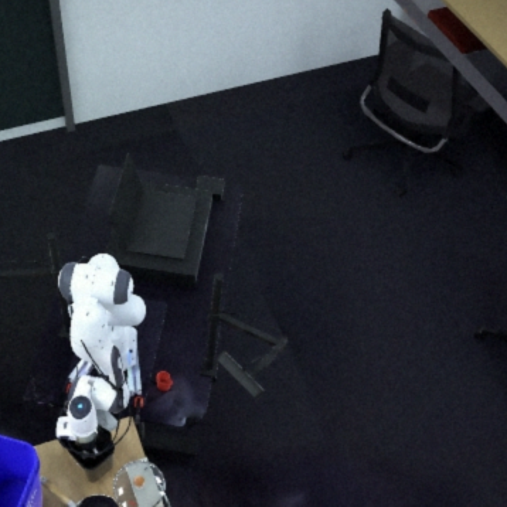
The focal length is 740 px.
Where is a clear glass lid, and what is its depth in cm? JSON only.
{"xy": [150, 482], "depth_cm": 240.7}
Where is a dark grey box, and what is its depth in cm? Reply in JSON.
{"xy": [132, 264], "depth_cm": 297.6}
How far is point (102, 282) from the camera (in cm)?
211.8
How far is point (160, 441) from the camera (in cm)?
326.9
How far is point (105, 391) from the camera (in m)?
2.293
